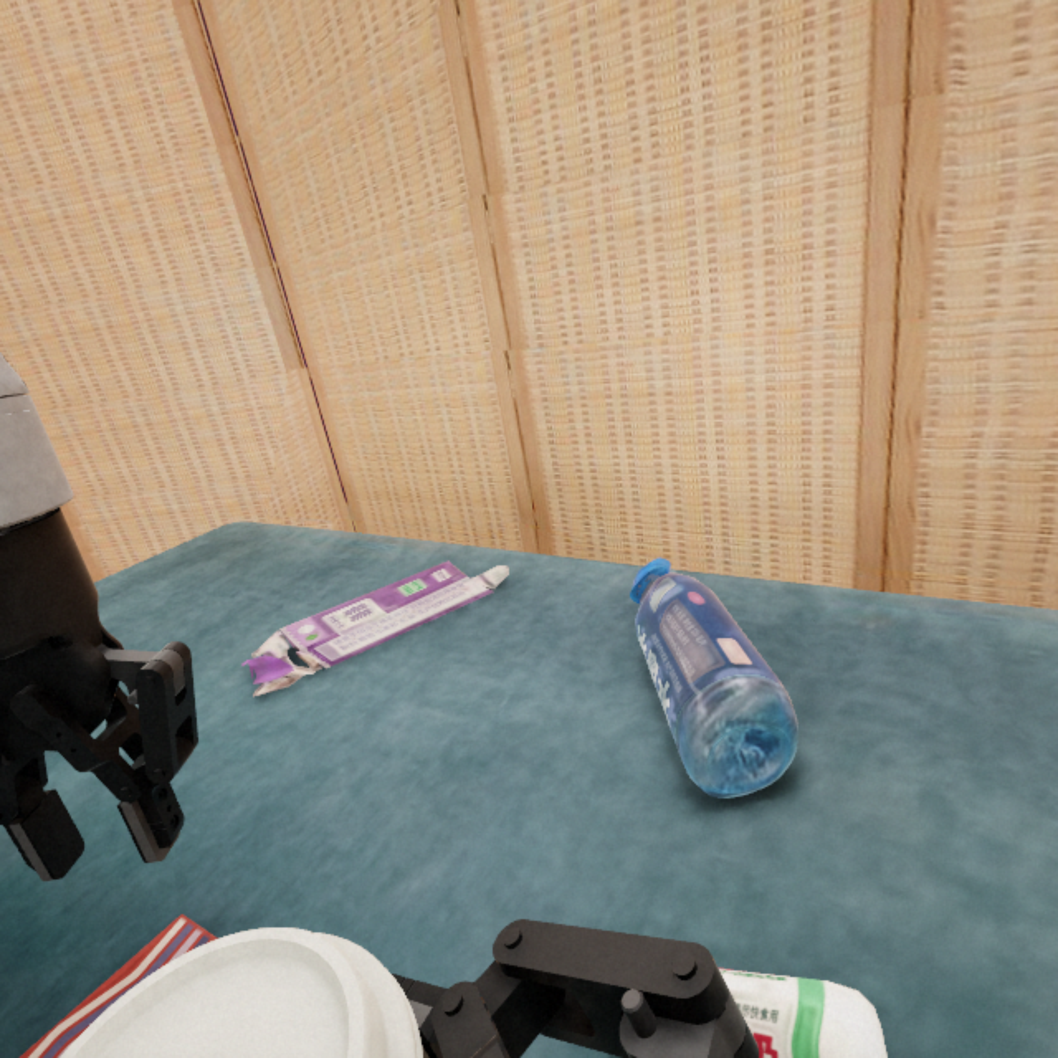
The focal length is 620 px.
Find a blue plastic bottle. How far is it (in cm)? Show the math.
Location: (693, 668)
Edge pixels: (659, 698), (765, 661)
Size in the image = sqrt((765 - 659)**2 + (698 - 661)**2) = 112 px
Physical size ~ 7.4 cm
Distance = focal length * physical size / size in the image = 620 * 7.4 / 112 = 41.0 cm
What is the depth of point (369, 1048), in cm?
12.4
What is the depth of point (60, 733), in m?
0.267
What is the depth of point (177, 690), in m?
0.277
